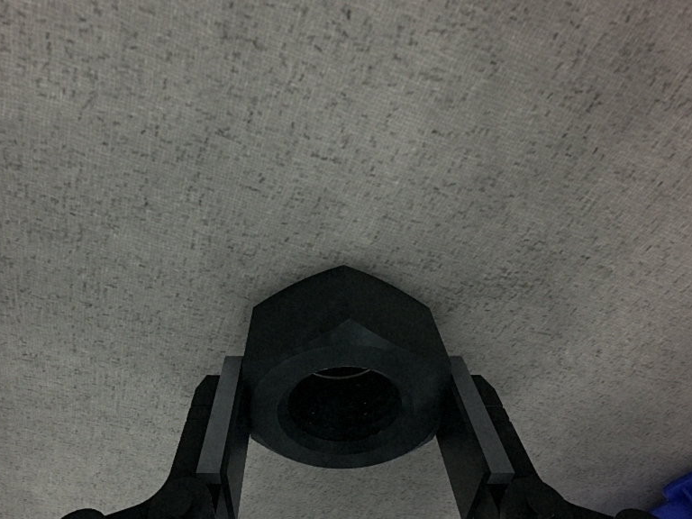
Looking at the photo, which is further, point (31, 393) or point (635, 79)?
point (31, 393)

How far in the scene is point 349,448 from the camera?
12.1 cm

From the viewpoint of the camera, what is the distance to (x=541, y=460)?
0.181 metres

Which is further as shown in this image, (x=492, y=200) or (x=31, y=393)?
(x=31, y=393)

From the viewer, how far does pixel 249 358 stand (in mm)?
103

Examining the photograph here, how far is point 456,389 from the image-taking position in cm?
10.8

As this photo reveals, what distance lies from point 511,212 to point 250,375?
84mm

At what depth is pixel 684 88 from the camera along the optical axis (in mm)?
103

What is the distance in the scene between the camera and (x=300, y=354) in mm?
98

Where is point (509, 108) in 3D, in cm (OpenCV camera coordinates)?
(3.9, -3.6, 10.1)

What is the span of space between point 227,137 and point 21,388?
0.126m

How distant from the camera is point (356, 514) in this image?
0.197 metres

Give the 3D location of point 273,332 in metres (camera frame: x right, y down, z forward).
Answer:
(-0.020, 0.020, 0.107)

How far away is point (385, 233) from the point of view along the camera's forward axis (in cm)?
11.7

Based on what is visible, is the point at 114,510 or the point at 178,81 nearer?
the point at 178,81

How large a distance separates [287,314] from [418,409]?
0.044 m

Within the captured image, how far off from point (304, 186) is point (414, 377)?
57 mm
